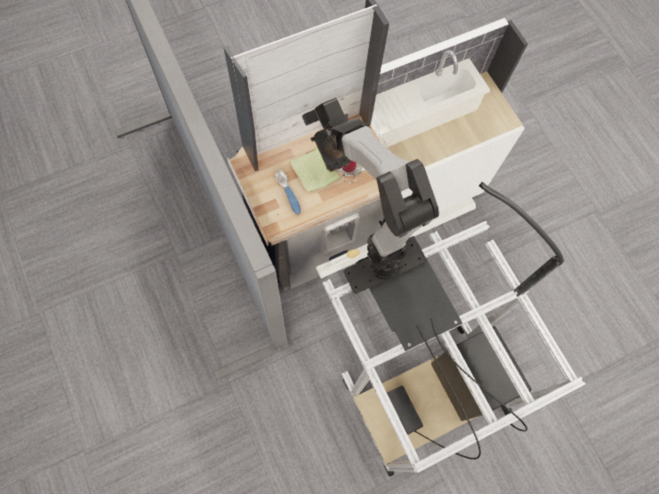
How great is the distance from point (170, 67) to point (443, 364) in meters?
1.142

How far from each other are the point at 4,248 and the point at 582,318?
2075 millimetres

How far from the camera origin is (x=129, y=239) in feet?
7.088

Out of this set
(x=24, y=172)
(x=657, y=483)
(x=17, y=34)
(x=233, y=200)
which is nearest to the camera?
(x=233, y=200)

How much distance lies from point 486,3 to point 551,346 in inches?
67.76

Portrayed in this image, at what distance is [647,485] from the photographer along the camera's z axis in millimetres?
1933

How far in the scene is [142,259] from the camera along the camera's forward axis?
2.135 metres

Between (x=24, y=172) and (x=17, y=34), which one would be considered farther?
(x=17, y=34)

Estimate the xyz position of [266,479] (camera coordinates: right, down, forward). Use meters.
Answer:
(-0.201, 0.739, 1.898)

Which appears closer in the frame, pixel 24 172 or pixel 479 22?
pixel 24 172

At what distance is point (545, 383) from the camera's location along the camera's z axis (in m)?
2.035

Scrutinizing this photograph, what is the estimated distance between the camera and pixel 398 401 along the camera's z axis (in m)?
1.875

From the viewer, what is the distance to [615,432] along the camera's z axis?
198.7 cm

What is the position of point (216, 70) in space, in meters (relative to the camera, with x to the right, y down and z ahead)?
(-0.459, -0.718, 2.425)

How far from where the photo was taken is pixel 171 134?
2315 mm

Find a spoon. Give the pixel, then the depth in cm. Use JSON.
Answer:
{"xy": [284, 177], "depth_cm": 160.0}

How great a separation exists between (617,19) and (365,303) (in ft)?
5.593

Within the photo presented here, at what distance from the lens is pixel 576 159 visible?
234.1 centimetres
